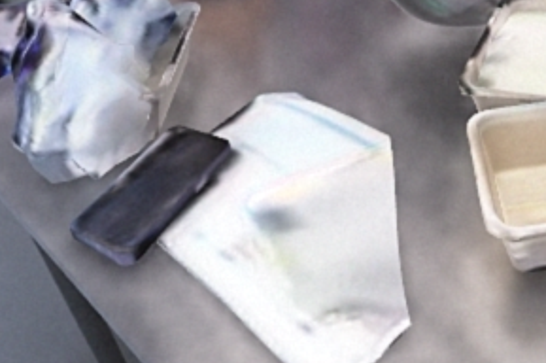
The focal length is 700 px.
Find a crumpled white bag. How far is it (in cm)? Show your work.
Pixel: (78, 125)
Opposite edges: (11, 68), (139, 96)
Size in the image = sqrt((139 - 11)**2 + (96 - 68)**2) = 131 px
Real size ~ 10.4 cm
Distance from the camera = focal length * real size / size in the image = 700 * 10.4 / 131 = 55.6 cm
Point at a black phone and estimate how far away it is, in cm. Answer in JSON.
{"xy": [140, 224], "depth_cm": 49.6}
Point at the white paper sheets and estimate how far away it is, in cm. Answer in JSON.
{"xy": [310, 208], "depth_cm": 50.6}
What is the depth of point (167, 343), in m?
0.421
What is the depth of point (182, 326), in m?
0.431
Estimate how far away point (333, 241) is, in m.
0.474
